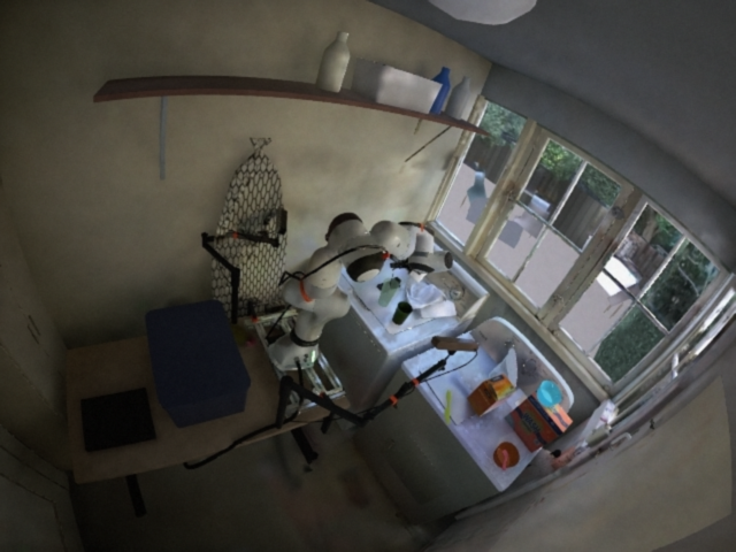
From where this photo was taken, how far away is the white cloth at pixel (438,306)? Use a full sentence.

Along the camera's viewing axis, the white cloth at pixel (438,306) is 1.71 m out.

From where this photo was taken, how far away is the detergent box at pixel (529,420)? Use a full sentence.

Along the camera's viewing axis, the detergent box at pixel (529,420) is 1.18 m out.

From where this photo was taken, how far away is the black rectangular slab at pixel (131,407)? Use a full sentence.

Along the camera's viewing axis, the black rectangular slab at pixel (131,407) is 0.91 m out.

From where this photo was taken, how far away is the spot at pixel (575,292)? Use a full sentence.

Along the camera's viewing axis, the spot at pixel (575,292) is 1.49 m out.

From where this photo was taken, how far away is the clear plastic container at pixel (506,366)? Use a full sentence.

Along the camera's viewing axis, the clear plastic container at pixel (506,366) is 1.39 m out.

